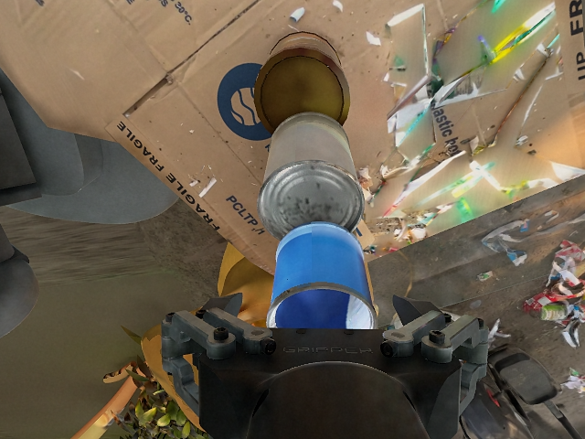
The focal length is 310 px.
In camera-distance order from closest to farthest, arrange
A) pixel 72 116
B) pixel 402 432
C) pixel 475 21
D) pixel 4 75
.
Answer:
pixel 402 432 → pixel 475 21 → pixel 72 116 → pixel 4 75

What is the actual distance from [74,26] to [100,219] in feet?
1.658

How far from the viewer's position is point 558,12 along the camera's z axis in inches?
12.33

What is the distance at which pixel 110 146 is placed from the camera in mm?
622

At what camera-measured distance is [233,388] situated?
99mm

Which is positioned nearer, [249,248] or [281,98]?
[281,98]

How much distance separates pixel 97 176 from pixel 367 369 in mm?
701

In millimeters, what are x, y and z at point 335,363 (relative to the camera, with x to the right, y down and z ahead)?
(12, 39, 85)

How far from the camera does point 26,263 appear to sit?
44.4 centimetres

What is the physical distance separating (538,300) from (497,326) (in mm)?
199

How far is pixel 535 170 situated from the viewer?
41.7 centimetres

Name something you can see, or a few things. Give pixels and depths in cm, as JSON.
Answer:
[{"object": "red white scraps", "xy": [573, 298], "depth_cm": 120.4}, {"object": "bare grey can", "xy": [330, 180], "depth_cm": 21.0}, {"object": "brown can", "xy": [320, 77], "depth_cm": 26.3}]

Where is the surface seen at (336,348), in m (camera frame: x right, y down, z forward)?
(0.017, 0.049, 0.118)

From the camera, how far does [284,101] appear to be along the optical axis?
275 mm

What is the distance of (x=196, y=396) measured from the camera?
0.128 meters

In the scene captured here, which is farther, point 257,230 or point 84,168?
point 84,168

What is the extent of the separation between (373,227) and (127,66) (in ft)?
1.267

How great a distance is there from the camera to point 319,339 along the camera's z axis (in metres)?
0.126
